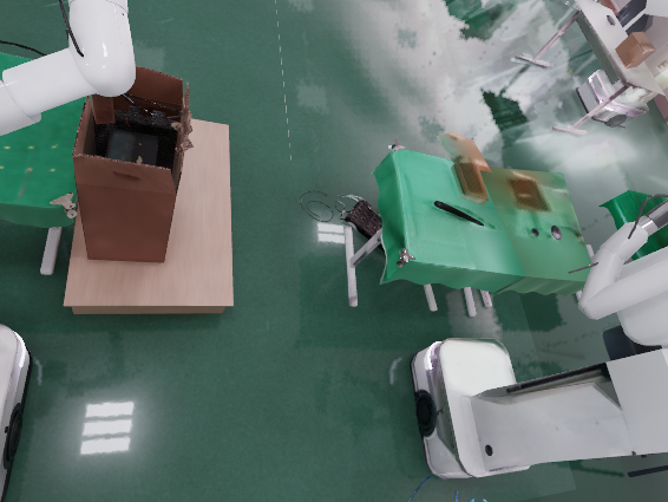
1. between the point at (361,194) and the point at (351,469) which is further from camera
the point at (361,194)
2. Determine the distance from the point at (216,186) to the point at (361,194). Roughly is fine.
1.0 m
3. How far do you reckon the point at (141,417) is from the point at (274,295)? Roughly is fine.
0.8 m
4. Which is more close to camera, the point at (141,417) or the point at (192,47)?
the point at (141,417)
5. From the viewpoint of this shot, is the point at (274,295) under 2 m away? Yes or no?
no
6. what depth is the point at (216,186) at
Roughly is fine.
2.3 m
